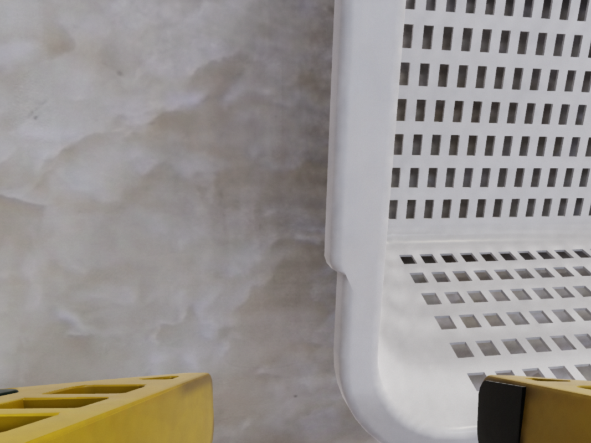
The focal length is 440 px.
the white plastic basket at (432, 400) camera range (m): 0.14
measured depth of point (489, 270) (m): 0.20
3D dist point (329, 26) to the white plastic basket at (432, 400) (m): 0.16
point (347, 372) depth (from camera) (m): 0.12
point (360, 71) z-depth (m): 0.10
